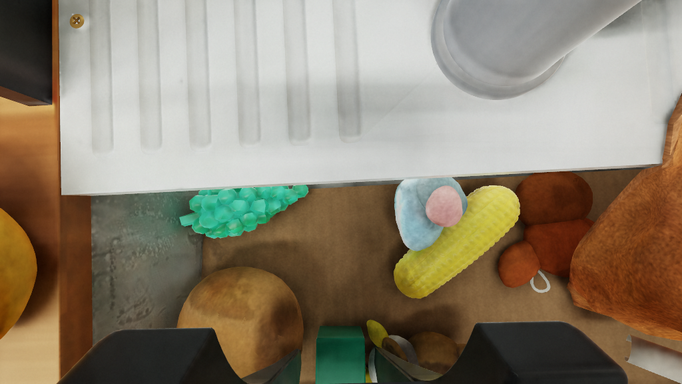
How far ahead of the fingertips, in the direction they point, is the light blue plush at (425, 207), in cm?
2.3 centimetres forward.
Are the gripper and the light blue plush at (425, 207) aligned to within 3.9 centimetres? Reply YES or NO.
NO
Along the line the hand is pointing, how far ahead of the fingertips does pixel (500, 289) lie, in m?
About 0.037 metres.
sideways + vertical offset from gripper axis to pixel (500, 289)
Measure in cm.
It's 11.4 centimetres to the right and 1.1 centimetres up.
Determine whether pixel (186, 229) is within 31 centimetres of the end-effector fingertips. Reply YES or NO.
YES
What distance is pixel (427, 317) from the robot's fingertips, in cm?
My estimate: 7.0 centimetres.
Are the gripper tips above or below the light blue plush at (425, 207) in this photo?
In the photo, the gripper tips are below the light blue plush at (425, 207).
